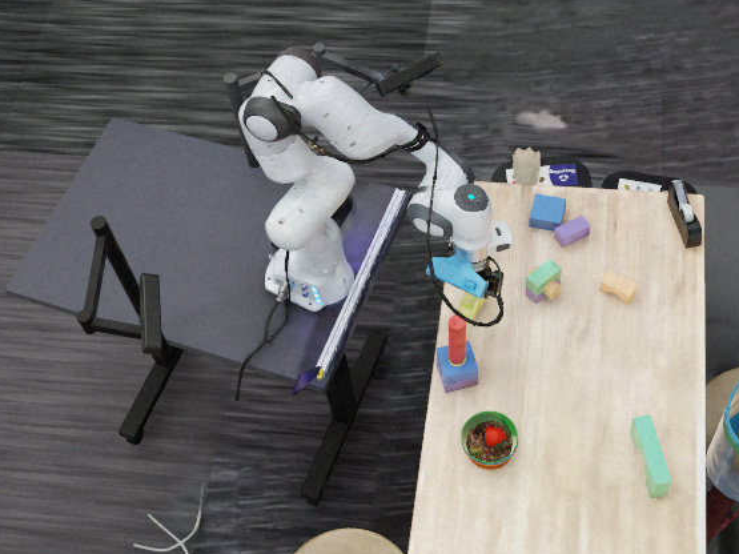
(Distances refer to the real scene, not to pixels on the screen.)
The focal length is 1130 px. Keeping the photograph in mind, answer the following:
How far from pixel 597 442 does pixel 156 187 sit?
1377mm

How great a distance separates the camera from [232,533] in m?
3.436

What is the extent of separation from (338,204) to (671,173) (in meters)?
1.852

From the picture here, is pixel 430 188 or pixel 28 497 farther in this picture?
pixel 28 497

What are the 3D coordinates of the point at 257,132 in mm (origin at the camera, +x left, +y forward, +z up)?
(222, 2242, 287)

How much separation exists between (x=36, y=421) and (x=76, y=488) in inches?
11.48

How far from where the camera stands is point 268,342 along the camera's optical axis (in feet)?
9.057

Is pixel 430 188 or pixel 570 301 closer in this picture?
pixel 430 188

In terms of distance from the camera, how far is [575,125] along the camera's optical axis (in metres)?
4.147

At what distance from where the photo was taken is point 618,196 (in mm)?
2770

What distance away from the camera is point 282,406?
3.649m

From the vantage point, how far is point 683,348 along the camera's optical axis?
8.305 ft

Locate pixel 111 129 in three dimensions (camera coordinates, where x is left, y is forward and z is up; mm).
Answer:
(730, 3187, 416)

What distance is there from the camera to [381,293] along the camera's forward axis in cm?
384.2

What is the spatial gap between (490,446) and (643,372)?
15.65 inches

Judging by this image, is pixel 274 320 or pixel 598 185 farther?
pixel 598 185

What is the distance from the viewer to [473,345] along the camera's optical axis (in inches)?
101.79

